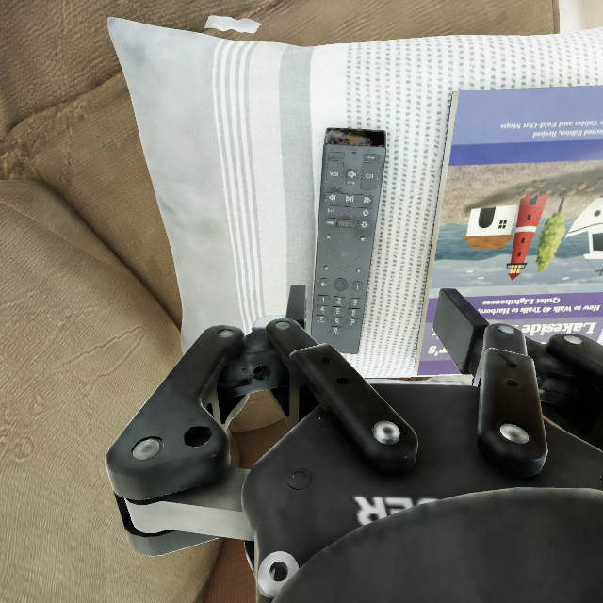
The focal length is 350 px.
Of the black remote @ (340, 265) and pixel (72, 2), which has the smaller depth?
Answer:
the black remote @ (340, 265)
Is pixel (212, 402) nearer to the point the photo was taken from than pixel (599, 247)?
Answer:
yep
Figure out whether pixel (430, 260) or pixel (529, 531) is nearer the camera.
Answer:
pixel (529, 531)
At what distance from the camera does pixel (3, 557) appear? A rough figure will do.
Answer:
around 29 cm
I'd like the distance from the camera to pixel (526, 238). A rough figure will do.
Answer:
around 27 cm
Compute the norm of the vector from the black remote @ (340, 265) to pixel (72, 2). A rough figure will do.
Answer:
around 37 cm
